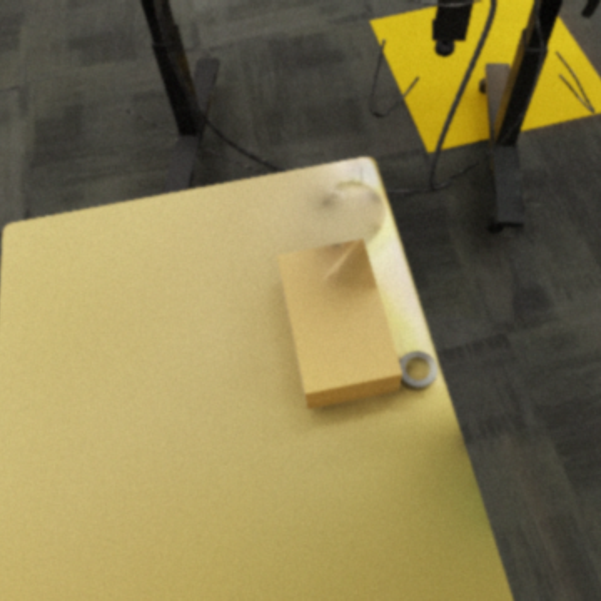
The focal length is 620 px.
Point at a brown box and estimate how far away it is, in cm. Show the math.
Position in the image: (331, 308)
Edges: (324, 245), (356, 398)
Span in the image = √((356 − 324)² + (398 − 245)²) = 156 px
True span ≈ 21.8 cm
Distance from the camera = focal length × true span / span in the image = 620 × 21.8 / 156 = 86.6 cm
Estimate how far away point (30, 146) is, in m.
1.98
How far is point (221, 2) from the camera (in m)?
2.24
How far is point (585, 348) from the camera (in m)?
1.53
